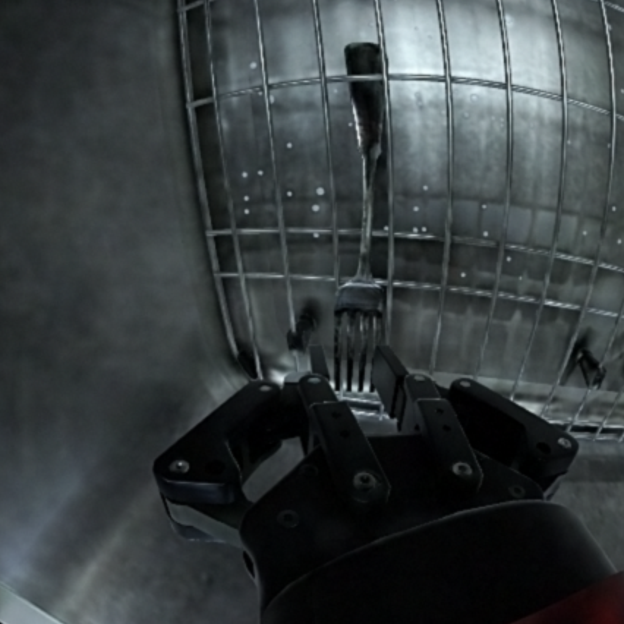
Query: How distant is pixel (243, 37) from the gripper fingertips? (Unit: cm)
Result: ~19.1 cm
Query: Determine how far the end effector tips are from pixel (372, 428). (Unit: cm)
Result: ~6.9 cm
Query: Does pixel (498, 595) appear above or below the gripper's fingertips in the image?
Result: below
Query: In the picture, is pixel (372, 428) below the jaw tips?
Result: yes
